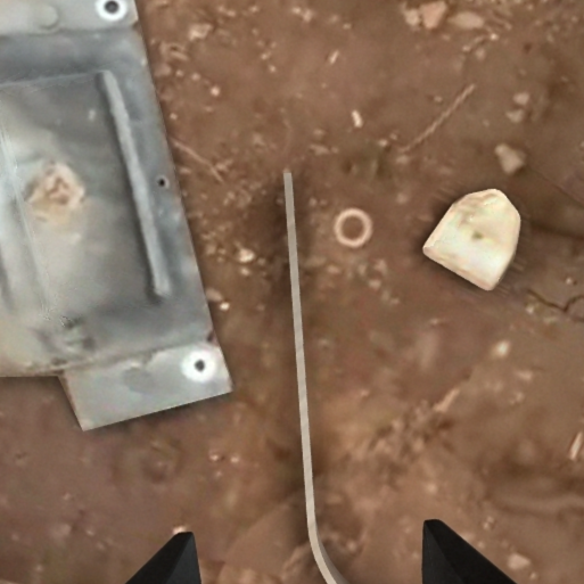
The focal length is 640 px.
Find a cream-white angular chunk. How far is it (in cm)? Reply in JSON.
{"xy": [461, 235], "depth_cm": 26.2}
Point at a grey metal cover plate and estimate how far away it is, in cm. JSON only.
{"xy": [128, 327], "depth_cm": 26.9}
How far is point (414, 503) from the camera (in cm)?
27.3
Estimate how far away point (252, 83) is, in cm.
27.5
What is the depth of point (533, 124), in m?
0.273
